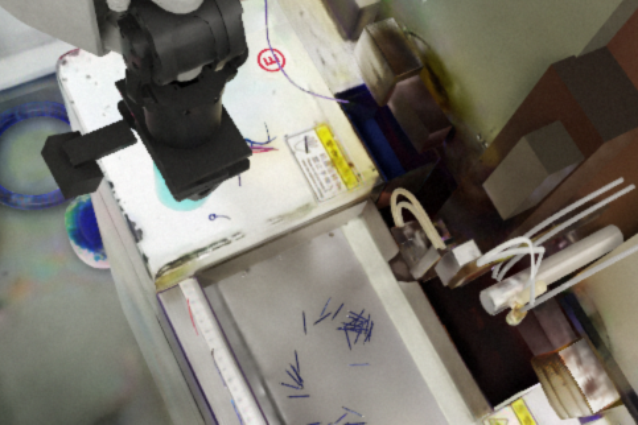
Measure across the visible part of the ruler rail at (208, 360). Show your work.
Real size ~ 4.5 cm
Endpoints: (187, 371), (232, 349)
Size in pixels = sqrt((232 - 187)**2 + (371 - 349)**2) = 50 px
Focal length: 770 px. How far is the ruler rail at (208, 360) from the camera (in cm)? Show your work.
Distance from the camera = focal length * real size / size in pixels = 770 * 4.5 / 50 = 69.3 cm
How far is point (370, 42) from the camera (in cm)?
77.5
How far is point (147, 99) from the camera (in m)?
0.519
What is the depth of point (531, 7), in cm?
60.9
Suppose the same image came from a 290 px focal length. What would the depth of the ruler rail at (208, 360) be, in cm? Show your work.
Distance from the camera = focal length * real size / size in pixels = 290 * 4.5 / 50 = 26.1 cm
